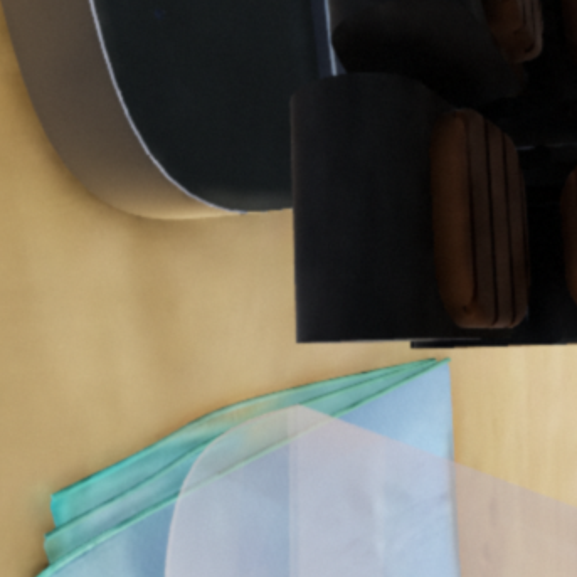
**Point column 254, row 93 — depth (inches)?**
6.8 inches

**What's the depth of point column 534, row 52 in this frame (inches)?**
2.2 inches

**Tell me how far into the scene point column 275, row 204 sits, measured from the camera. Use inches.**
7.1 inches

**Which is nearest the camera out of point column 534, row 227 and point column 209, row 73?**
Point column 534, row 227

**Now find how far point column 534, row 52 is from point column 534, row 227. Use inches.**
0.7 inches

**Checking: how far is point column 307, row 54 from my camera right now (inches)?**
7.2 inches

